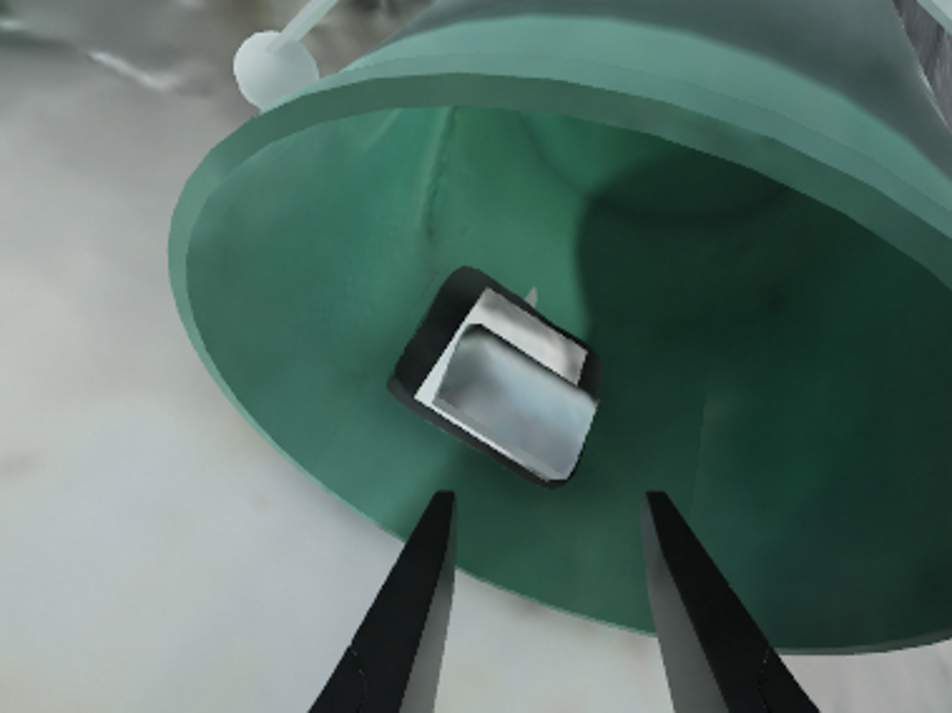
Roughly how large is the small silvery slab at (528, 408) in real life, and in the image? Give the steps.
Real size ≈ 4.9 cm
Endpoints: (449, 359), (582, 442)
Size in pixels = sqrt((582 - 449)^2 + (442 - 359)^2) = 157 px
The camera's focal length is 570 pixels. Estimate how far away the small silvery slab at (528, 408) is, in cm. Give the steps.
Depth = focal length * real size / size in pixels = 570 * 4.9 / 157 = 17.8 cm
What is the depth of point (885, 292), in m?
0.176
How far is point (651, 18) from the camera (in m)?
0.082
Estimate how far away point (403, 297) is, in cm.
21.3
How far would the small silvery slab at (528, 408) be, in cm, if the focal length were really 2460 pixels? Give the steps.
Depth = focal length * real size / size in pixels = 2460 * 4.9 / 157 = 76.8 cm
